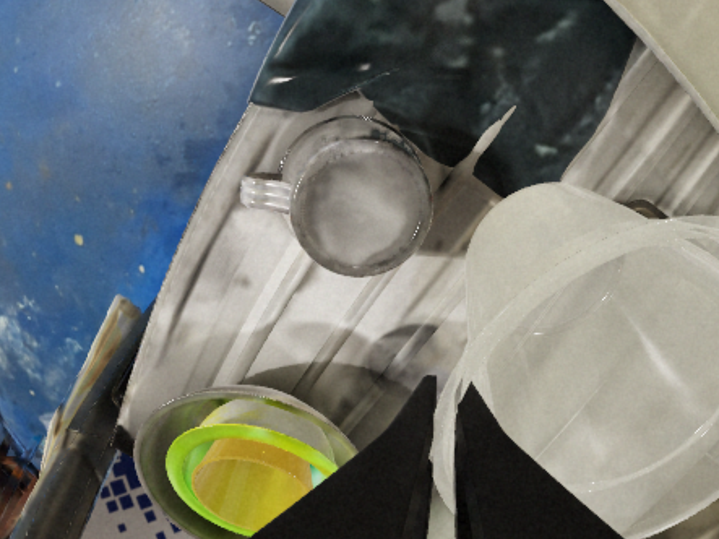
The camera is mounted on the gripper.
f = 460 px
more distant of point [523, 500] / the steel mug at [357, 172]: The steel mug at [357, 172].
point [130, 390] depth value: 34.3 cm.
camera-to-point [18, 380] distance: 141.6 cm.
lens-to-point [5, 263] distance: 119.6 cm.
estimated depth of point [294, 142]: 25.3 cm.
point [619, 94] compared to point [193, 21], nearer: Point [619, 94].
